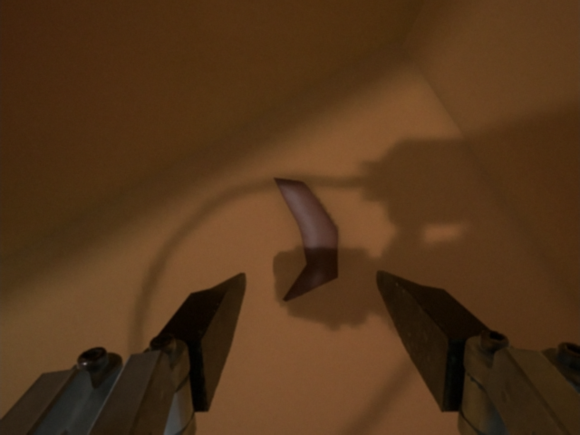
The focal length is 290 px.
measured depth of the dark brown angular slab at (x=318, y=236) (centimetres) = 15.2
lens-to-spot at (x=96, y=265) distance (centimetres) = 16.3
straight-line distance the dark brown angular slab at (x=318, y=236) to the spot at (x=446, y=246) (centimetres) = 7.0
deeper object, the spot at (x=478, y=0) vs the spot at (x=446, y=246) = spot at (x=446, y=246)
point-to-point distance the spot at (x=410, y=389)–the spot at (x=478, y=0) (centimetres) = 18.0
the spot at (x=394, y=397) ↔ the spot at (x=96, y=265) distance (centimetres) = 17.8
